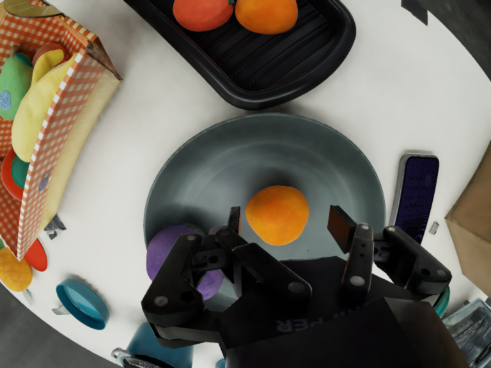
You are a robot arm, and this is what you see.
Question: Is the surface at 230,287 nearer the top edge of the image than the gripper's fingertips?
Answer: no

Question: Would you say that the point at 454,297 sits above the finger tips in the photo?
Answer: no

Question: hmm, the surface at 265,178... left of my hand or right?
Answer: left

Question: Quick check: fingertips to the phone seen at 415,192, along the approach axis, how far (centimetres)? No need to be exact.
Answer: 4 centimetres

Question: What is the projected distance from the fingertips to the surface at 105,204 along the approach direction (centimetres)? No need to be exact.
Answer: 5 centimetres

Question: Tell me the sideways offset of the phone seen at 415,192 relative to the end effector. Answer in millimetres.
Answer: right 176 millimetres

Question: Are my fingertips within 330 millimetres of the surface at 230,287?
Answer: yes

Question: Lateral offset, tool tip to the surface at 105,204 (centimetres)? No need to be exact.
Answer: left 20 centimetres

